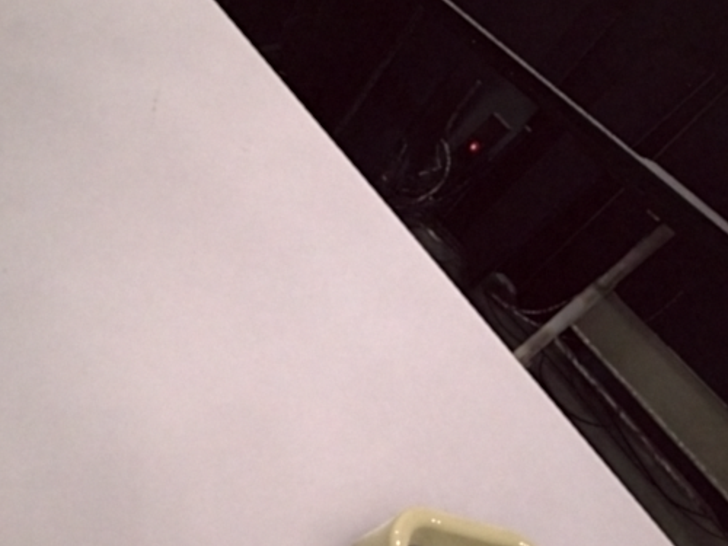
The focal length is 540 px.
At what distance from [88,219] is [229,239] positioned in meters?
0.081

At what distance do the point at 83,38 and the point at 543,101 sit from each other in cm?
91.4

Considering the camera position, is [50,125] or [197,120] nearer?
[50,125]

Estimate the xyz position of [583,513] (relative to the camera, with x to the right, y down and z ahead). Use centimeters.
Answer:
(12.9, 14.2, 32.6)

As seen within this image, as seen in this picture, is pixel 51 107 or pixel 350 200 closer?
pixel 51 107

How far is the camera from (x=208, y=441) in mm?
220

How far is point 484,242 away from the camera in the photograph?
197.3cm

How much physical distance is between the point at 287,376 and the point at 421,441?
0.270ft

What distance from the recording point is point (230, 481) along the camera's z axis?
0.214 meters

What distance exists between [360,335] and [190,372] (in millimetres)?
118

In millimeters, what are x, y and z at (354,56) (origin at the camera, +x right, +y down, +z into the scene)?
(-34, -694, 1732)

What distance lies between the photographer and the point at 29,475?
17.4cm

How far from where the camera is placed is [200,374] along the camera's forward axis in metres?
0.242

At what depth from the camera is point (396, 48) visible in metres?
1.550

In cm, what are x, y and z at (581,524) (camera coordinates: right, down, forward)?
(12.5, 14.5, 31.8)

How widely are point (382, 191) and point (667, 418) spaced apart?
112.5cm

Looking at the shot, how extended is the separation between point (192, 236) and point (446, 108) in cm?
162.6

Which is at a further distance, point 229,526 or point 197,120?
point 197,120

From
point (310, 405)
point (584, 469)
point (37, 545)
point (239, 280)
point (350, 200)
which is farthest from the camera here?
point (350, 200)

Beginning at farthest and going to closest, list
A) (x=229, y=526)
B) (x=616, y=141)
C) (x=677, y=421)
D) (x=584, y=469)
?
1. (x=677, y=421)
2. (x=616, y=141)
3. (x=584, y=469)
4. (x=229, y=526)

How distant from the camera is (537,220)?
68.18 inches

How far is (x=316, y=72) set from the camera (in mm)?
1813

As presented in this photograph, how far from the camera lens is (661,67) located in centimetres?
160.8
